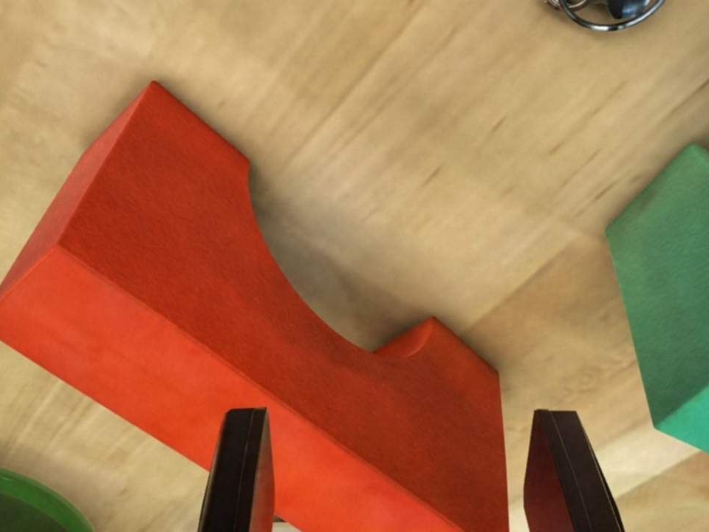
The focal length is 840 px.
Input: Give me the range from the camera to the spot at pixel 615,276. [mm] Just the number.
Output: 261
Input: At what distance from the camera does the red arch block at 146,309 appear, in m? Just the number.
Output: 0.182
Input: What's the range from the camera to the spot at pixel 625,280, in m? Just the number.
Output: 0.227
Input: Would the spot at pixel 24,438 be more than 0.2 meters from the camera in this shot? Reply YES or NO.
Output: YES
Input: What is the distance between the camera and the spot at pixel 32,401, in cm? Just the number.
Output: 32.4
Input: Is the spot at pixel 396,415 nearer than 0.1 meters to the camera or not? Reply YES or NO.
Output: NO
